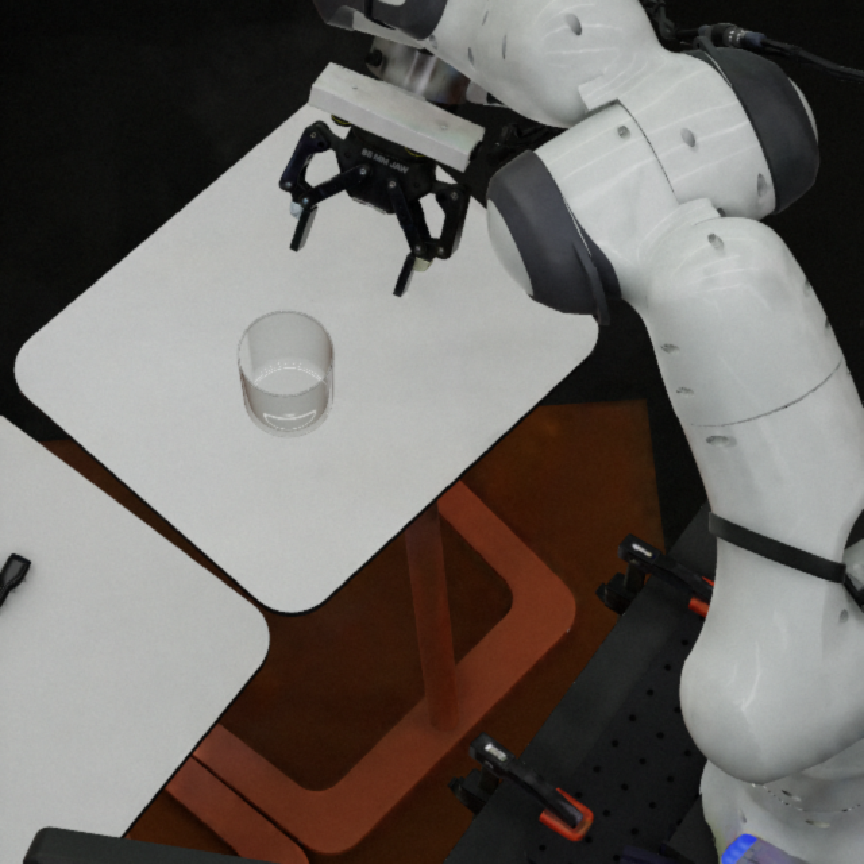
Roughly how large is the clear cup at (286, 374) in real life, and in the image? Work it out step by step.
Real size ~ 11.1 cm
Edges: (286, 310), (286, 437)
Size in the image = 437 - 310 = 127 px
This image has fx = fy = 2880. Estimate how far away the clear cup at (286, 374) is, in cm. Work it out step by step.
Depth = focal length * real size / size in the image = 2880 * 11.1 / 127 = 251.7 cm
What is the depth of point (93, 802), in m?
2.333
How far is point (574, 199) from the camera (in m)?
1.777
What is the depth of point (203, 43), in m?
3.389
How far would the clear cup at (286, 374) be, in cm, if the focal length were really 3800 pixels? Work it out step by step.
Depth = focal length * real size / size in the image = 3800 * 11.1 / 127 = 332.1 cm
